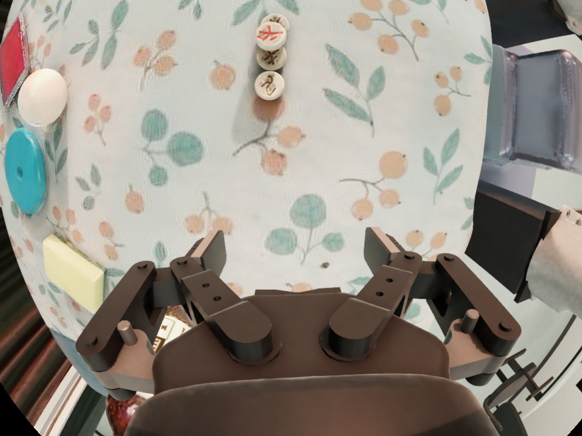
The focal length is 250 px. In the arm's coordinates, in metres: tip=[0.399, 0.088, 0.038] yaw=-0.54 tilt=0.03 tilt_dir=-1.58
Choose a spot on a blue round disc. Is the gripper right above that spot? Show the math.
Blue round disc: at (25, 163)
Going straight down, the gripper lands at: (292, 204)
Error right in the picture ~ -0.344 m
Error up in the picture ~ 0.063 m
Picture right, in the arm's axes = (cos(yaw), sin(yaw)) = (cos(-0.54), sin(-0.54)) = (0.858, -0.514)
Picture up, in the arm's axes = (-sin(yaw), cos(yaw)) = (0.514, 0.858)
Move = error right * picture right + error up * picture up = -0.344 * (0.858, -0.514) + 0.063 * (0.514, 0.858) = (-0.263, 0.231) m
New position = tip + move = (0.399, 0.088) + (-0.263, 0.231) = (0.136, 0.319) m
Length of the move = sqrt((-0.263)**2 + 0.231**2) = 0.350 m
Lined up (within 0.02 m)? 0.350 >= 0.02, so no
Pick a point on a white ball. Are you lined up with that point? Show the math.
White ball: at (39, 102)
Going straight down, the gripper lands at: (292, 204)
Error right in the picture ~ -0.245 m
Error up in the picture ~ 0.120 m
Picture right, in the arm's axes = (cos(yaw), sin(yaw)) = (cos(-0.54), sin(-0.54)) = (0.858, -0.514)
Picture up, in the arm's axes = (-sin(yaw), cos(yaw)) = (0.514, 0.858)
Move = error right * picture right + error up * picture up = -0.245 * (0.858, -0.514) + 0.120 * (0.514, 0.858) = (-0.149, 0.229) m
New position = tip + move = (0.399, 0.088) + (-0.149, 0.229) = (0.250, 0.317) m
Length of the move = sqrt((-0.149)**2 + 0.229**2) = 0.273 m
Lined up (within 0.02 m)? 0.273 >= 0.02, so no
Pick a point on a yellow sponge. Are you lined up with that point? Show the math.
Yellow sponge: at (86, 278)
Going straight down, the gripper lands at: (292, 204)
Error right in the picture ~ -0.248 m
Error up in the picture ~ -0.080 m
Picture right, in the arm's axes = (cos(yaw), sin(yaw)) = (cos(-0.54), sin(-0.54)) = (0.858, -0.514)
Picture up, in the arm's axes = (-sin(yaw), cos(yaw)) = (0.514, 0.858)
Move = error right * picture right + error up * picture up = -0.248 * (0.858, -0.514) + (-0.080) * (0.514, 0.858) = (-0.254, 0.059) m
New position = tip + move = (0.399, 0.088) + (-0.254, 0.059) = (0.145, 0.147) m
Length of the move = sqrt((-0.254)**2 + 0.059**2) = 0.261 m
Lined up (within 0.02 m)? 0.261 >= 0.02, so no
